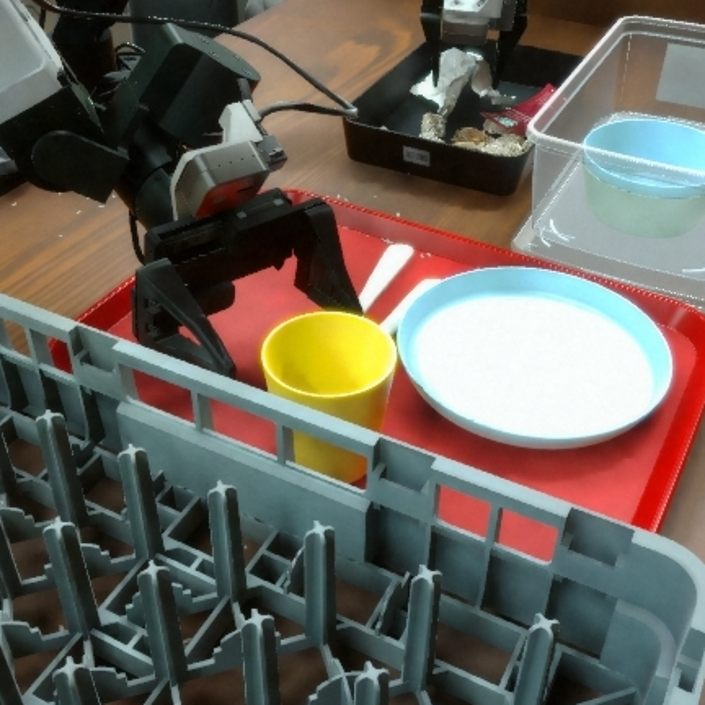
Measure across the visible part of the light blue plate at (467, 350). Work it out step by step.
True size ≈ 18.5 cm
Opposite edges: (399, 358), (672, 358)
Apparent size = 672 − 399 = 273 px
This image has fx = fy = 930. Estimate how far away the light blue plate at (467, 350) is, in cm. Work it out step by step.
Distance = focal length × true size ÷ apparent size = 930 × 18.5 ÷ 273 = 63.0 cm
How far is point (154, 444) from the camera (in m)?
0.53
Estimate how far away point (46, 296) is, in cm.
71.7
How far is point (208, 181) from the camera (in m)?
0.52
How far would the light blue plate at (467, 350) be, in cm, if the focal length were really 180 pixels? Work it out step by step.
Distance = focal length × true size ÷ apparent size = 180 × 18.5 ÷ 273 = 12.2 cm
